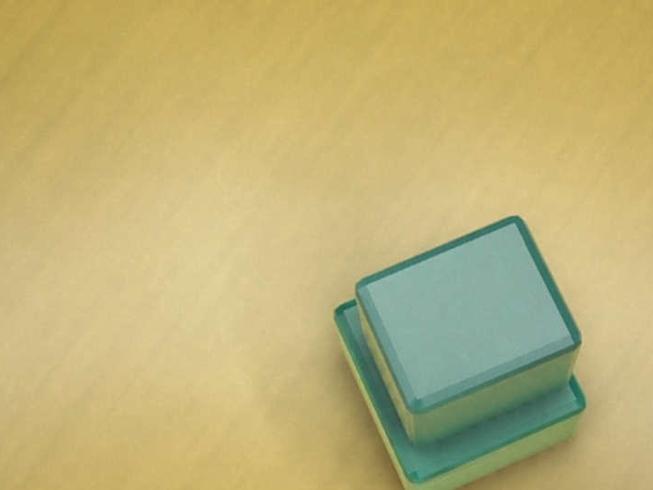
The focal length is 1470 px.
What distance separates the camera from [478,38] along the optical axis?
1.083 feet

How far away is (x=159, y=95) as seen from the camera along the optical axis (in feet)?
1.089

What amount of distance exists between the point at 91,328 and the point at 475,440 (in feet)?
0.299

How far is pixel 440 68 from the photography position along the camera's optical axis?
1.078ft

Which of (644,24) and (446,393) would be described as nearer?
(446,393)

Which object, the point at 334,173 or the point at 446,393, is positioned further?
the point at 334,173

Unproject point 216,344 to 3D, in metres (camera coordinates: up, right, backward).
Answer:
(-0.021, -0.023, -0.312)

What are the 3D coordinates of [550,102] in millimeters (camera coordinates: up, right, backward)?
(31, 49, -324)

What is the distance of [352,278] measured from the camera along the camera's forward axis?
0.315m

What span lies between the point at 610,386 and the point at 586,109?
6.2 cm

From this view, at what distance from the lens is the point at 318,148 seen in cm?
32.5

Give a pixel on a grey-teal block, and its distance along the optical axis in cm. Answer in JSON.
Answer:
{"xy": [484, 290], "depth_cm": 24.8}

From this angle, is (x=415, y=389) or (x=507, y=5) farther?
(x=507, y=5)

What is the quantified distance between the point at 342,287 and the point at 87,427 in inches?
2.43

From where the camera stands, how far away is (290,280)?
31.6 cm

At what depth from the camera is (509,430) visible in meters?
0.273

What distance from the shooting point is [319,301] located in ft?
1.029

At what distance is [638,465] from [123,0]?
0.156 m
